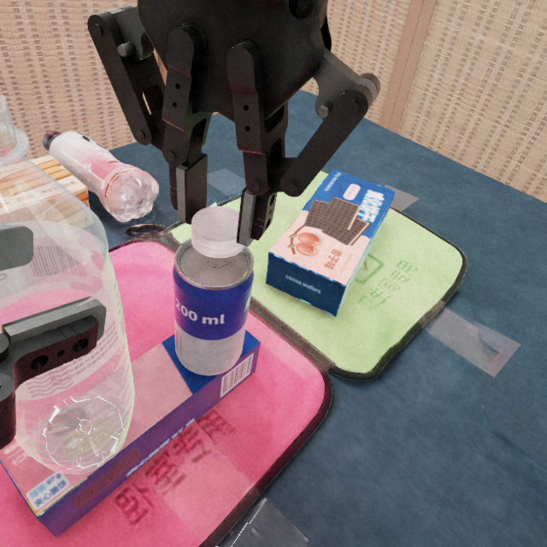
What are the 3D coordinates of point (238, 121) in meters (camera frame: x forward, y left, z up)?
(0.184, 0.016, 0.067)

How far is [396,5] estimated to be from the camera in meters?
1.05

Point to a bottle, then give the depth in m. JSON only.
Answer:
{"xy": [101, 171], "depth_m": 0.499}

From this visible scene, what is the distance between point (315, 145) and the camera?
0.18m

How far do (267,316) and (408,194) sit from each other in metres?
0.36

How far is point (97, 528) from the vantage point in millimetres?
287

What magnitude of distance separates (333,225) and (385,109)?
0.85 meters

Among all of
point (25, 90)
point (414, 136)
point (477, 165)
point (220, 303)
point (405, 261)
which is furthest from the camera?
point (414, 136)

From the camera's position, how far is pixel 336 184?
0.56 meters

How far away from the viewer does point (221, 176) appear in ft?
2.06

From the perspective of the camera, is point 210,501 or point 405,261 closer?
point 210,501

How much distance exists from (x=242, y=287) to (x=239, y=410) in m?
0.14

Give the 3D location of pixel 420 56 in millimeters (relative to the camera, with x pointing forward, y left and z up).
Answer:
(1058, -372, 546)

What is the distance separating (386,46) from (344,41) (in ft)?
0.45

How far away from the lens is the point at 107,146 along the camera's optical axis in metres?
1.07

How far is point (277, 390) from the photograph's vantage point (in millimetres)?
382

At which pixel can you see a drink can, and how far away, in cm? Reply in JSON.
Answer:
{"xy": [219, 333], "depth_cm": 28.7}

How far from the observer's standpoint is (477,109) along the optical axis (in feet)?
3.28

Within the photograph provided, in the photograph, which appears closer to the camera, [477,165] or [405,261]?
[405,261]
